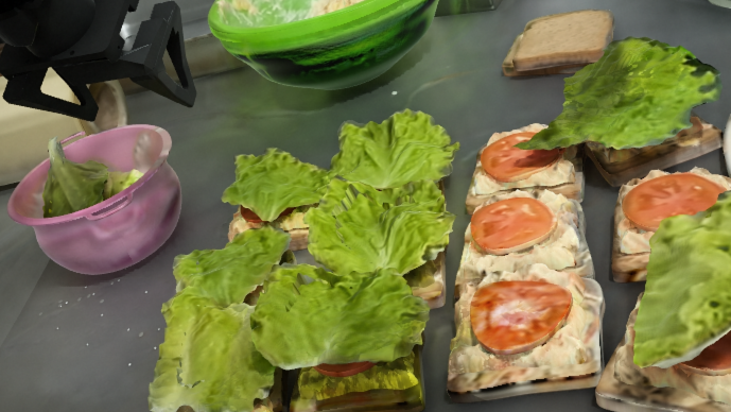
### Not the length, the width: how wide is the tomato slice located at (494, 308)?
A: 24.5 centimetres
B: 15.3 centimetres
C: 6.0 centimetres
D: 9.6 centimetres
C: 6.0 centimetres

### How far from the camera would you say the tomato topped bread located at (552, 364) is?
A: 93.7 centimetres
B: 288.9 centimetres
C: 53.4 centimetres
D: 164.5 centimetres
C: 53.4 centimetres

